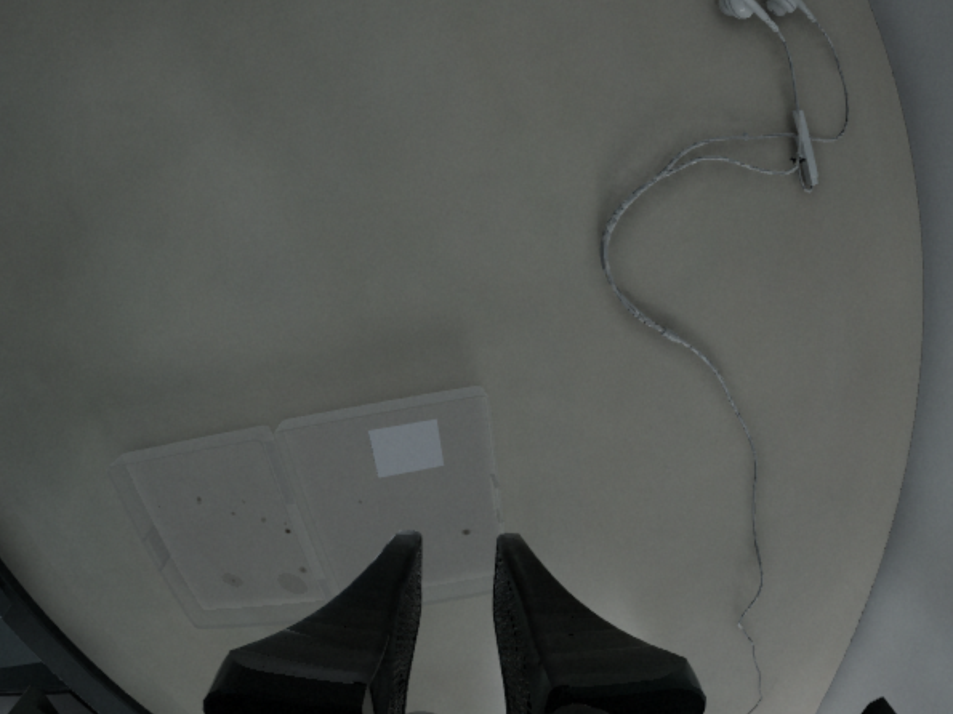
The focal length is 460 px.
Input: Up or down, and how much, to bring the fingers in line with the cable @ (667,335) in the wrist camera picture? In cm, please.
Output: up 5.1
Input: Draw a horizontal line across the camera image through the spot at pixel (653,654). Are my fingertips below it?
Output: no
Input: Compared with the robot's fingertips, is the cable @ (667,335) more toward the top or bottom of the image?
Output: top
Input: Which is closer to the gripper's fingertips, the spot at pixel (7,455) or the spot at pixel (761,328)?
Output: spot at pixel (761,328)
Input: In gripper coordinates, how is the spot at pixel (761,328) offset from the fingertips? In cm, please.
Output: right 15.8, up 5.7 and forward 10.2
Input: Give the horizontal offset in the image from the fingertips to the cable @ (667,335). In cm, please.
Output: right 9.4
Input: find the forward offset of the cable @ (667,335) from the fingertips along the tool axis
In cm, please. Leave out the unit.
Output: 9.0
